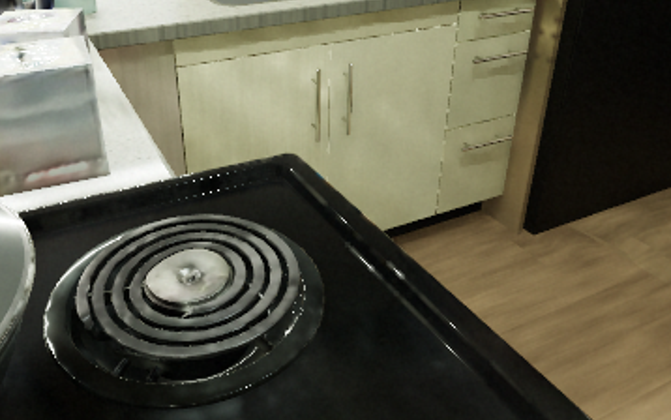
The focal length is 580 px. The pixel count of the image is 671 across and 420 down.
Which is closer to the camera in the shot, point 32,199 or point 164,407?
point 164,407

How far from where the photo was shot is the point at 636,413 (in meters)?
1.498

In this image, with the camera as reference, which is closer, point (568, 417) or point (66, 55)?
point (568, 417)

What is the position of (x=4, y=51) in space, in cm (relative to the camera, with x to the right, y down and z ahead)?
(-36.4, -17.4, 58.3)

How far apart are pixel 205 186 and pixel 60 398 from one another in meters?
0.228

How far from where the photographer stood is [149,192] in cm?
48.3

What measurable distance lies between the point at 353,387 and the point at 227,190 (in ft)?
0.770

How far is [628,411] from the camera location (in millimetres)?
1501

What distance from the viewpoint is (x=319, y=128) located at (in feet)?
4.986

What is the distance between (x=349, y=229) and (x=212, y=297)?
12.3cm

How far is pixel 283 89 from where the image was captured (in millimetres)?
1448

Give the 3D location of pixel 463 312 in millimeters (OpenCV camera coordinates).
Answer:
(75, 60, 376)

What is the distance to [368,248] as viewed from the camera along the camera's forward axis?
0.432 metres

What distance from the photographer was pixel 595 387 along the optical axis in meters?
1.555

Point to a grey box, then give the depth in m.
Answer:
(32, 111), 0.549 m

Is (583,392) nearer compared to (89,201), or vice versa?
(89,201)

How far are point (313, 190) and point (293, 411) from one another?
21.3cm

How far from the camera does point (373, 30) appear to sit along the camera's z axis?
4.923 feet
